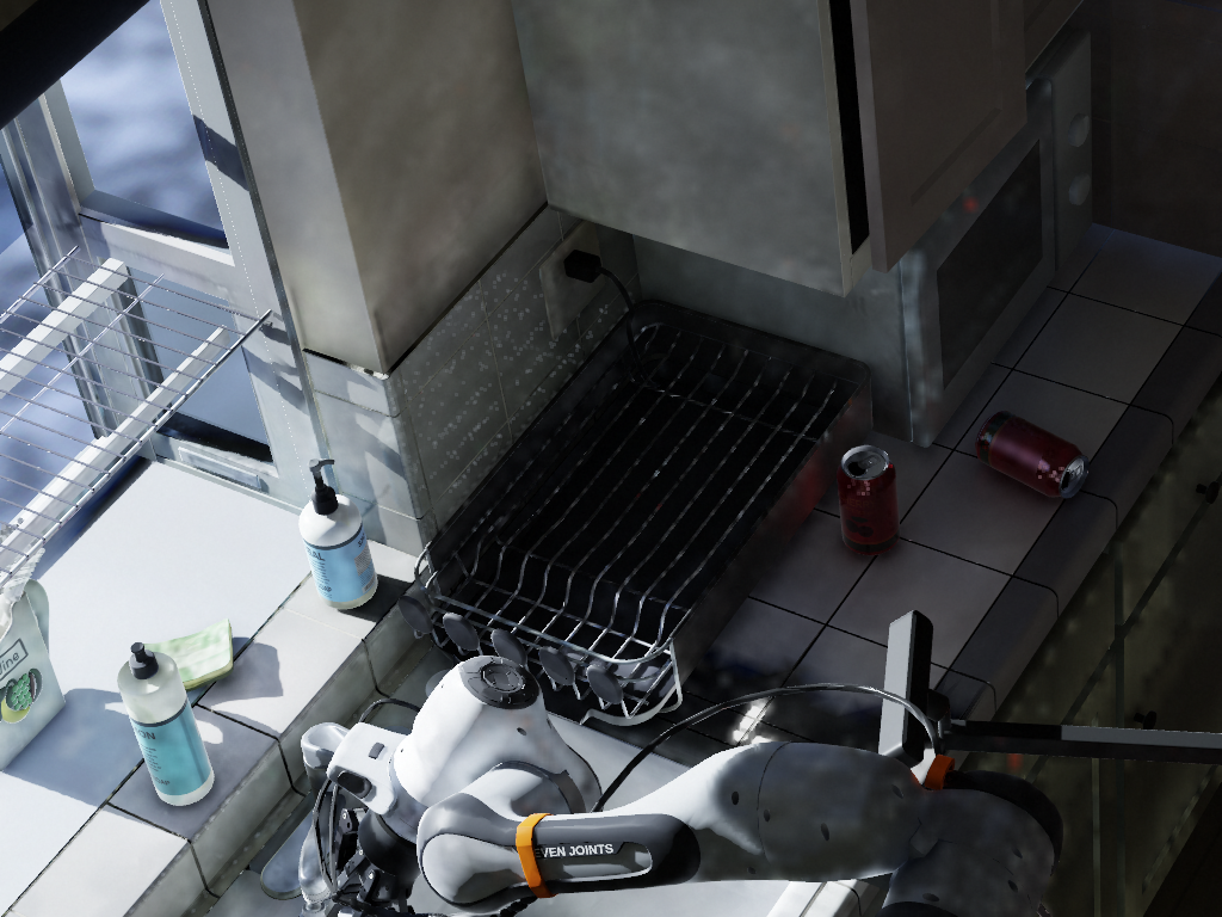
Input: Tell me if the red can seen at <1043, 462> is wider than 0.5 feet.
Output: No
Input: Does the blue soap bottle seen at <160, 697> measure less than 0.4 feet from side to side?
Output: Yes
